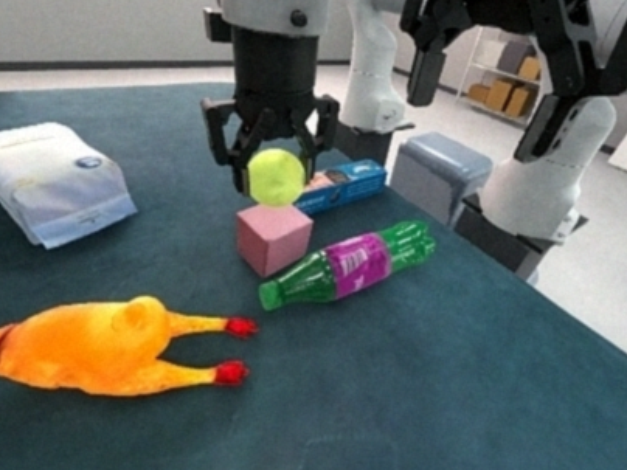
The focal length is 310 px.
Give me the depth of the green plastic bottle at pixel <336, 279>.
A. 35.7 centimeters
B. 75.1 centimeters
C. 16.9 centimeters
D. 158.1 centimeters
A
Report the point-to-point distance between the pink block at pixel <263, 247> and the yellow rubber chicken at pixel <101, 345>.
A. 16.4 centimeters
B. 36.0 centimeters
C. 78.7 centimeters
D. 7.5 centimeters
A
What is the depth value of the spot at pixel <300, 11>?
A. 32.2 centimeters
B. 22.0 centimeters
B
How far off is the green plastic bottle at pixel <336, 279> from the white rectangular pack at pixel <61, 171>?
A. 22.5 centimeters
B. 13.7 centimeters
C. 8.4 centimeters
D. 36.9 centimeters
D
What is the true 3D distance from the yellow ball at pixel <273, 179> to the spot at pixel <160, 318>?
A. 16.2 centimeters
B. 8.6 centimeters
A
i need the depth for the white rectangular pack at pixel <61, 171>
A. 20.0 centimeters
B. 42.2 centimeters
B
what's the real distance the spot at pixel <245, 3> to the spot at pixel <576, 300>
A. 400.3 centimeters
B. 183.5 centimeters
B
